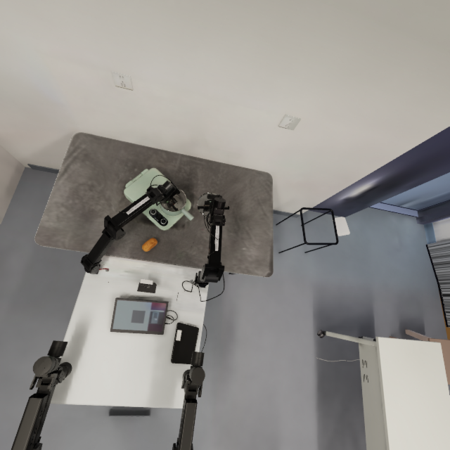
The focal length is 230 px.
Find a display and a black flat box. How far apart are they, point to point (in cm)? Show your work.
Display: pixel (130, 320), depth ≈ 121.5 cm
Black flat box: pixel (187, 335), depth ≈ 126.9 cm
Gap in the image plane ≈ 31.1 cm
Depth gap = 126.9 - 121.5 = 5.4 cm
Straight-line distance = √(gap in the image plane² + depth gap²) = √(31.1² + 5.4²) = 31.6 cm
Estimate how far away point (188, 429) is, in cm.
96.0
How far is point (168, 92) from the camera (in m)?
1.143
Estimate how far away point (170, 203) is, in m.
1.276
